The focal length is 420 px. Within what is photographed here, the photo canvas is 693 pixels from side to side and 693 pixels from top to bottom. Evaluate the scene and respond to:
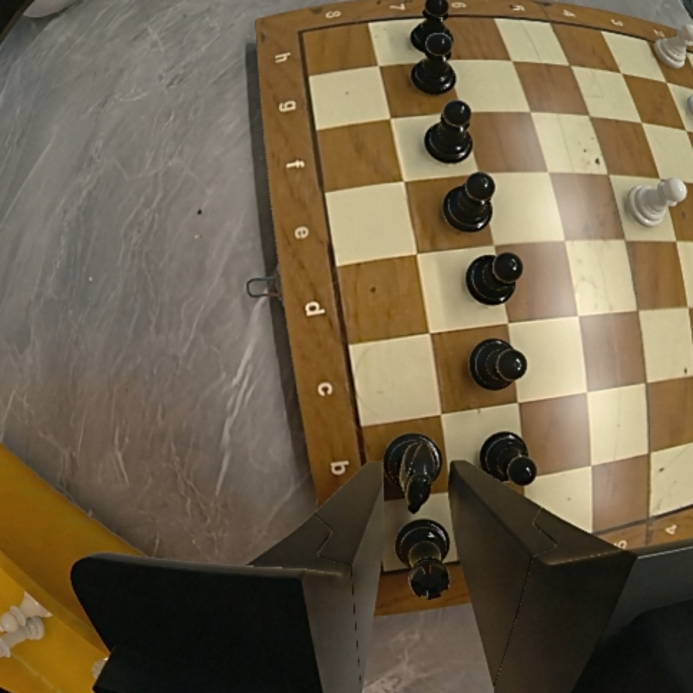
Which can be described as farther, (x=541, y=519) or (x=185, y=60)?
(x=185, y=60)

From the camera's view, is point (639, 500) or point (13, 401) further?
point (13, 401)

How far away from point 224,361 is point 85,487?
3.45 inches

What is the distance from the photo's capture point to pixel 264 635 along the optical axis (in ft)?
0.11

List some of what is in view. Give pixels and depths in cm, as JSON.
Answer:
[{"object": "black pawn", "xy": [503, 371], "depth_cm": 10.5}]

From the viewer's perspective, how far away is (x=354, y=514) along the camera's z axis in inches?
2.82

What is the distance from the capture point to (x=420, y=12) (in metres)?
0.14

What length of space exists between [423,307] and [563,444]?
0.07m

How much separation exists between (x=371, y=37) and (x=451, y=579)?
20.2 cm

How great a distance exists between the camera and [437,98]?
0.13 metres

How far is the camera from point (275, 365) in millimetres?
147

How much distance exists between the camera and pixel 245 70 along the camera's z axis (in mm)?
154

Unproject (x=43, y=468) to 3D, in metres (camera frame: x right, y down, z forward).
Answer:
(-0.141, 0.050, 0.155)

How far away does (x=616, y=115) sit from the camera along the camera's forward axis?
12.7 centimetres

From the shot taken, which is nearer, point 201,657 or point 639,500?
point 201,657

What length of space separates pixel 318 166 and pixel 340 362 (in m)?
0.07

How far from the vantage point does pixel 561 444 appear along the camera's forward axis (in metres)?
0.12

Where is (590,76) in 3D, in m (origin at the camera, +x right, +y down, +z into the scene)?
(0.094, -0.114, 0.128)
